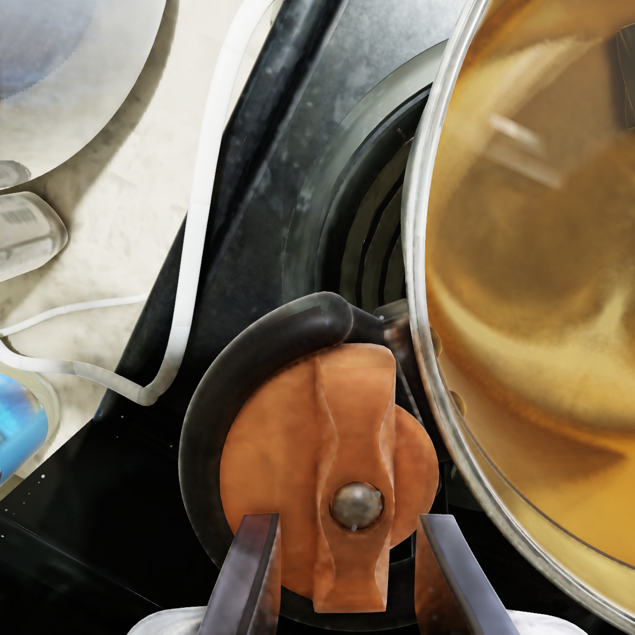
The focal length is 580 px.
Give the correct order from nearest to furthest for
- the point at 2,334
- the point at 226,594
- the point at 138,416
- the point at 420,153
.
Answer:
the point at 226,594, the point at 420,153, the point at 138,416, the point at 2,334

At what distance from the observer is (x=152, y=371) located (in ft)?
1.045

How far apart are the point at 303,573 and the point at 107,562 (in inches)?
6.03

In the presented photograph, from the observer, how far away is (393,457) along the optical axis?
0.131 metres

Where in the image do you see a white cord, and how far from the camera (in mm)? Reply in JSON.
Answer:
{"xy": [181, 322], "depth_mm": 261}

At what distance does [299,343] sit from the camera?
0.413ft

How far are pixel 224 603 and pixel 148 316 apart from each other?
0.758ft

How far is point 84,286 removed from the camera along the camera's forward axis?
1.182 feet

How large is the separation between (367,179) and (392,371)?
0.182 meters

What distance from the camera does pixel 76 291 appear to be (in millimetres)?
362

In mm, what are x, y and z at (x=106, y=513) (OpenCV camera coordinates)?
(-100, 93, 276)

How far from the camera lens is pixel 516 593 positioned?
335mm

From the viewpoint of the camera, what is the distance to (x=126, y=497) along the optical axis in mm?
291

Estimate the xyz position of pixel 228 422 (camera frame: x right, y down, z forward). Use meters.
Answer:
(-0.020, 0.024, 0.130)

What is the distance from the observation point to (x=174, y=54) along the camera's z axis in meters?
0.311

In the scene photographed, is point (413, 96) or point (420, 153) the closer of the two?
point (420, 153)

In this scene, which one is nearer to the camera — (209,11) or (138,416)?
(209,11)

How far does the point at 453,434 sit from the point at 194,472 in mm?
61
